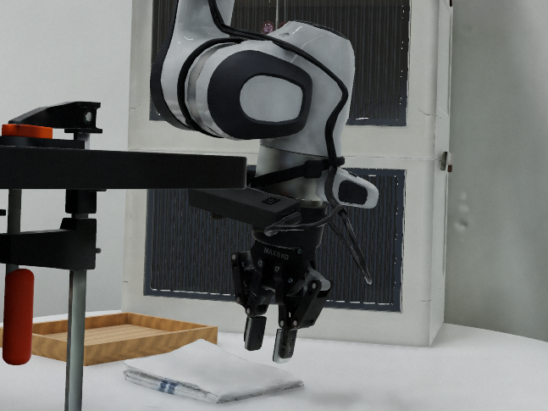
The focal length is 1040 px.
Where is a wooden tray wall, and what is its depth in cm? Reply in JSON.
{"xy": [171, 337], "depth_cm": 136.9}
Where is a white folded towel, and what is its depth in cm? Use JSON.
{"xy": [191, 368], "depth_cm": 116.2}
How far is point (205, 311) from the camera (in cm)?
155.2
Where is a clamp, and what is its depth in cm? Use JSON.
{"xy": [80, 241], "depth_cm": 91.3}
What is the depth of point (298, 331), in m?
1.515
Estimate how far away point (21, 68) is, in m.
2.010
